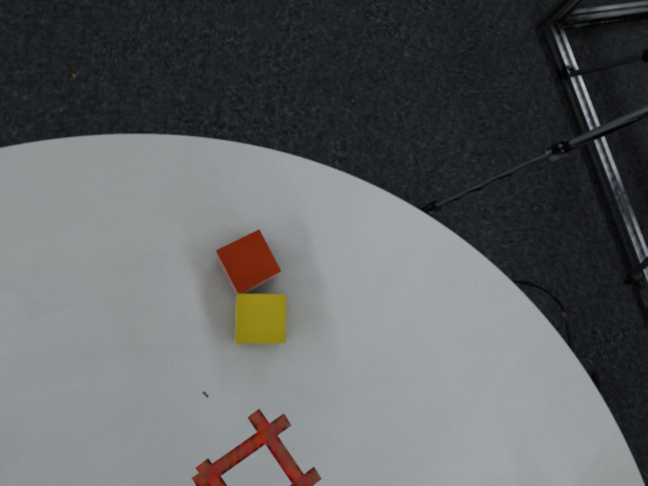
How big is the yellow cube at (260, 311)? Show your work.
Physical size ≈ 4.9 cm
Opposite edges: (260, 293), (260, 343)
Apparent size = 343 - 293 = 50 px
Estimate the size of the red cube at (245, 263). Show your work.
Physical size ≈ 5.4 cm
Opposite edges: (225, 274), (270, 251)
Apparent size = √((270 - 225)² + (274 - 251)²) = 51 px
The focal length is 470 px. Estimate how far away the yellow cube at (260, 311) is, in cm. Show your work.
Depth = focal length · physical size / apparent size = 470 · 4.9 / 50 = 46.1 cm
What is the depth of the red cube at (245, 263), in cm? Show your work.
Depth = focal length · physical size / apparent size = 470 · 5.4 / 51 = 49.8 cm
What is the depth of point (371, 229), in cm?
56.7
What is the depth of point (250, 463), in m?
0.493
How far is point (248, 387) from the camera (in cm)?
50.7
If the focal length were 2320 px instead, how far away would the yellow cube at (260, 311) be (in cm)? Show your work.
Depth = focal length · physical size / apparent size = 2320 · 4.9 / 50 = 227.4 cm
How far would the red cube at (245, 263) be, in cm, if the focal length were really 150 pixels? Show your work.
Depth = focal length · physical size / apparent size = 150 · 5.4 / 51 = 15.9 cm
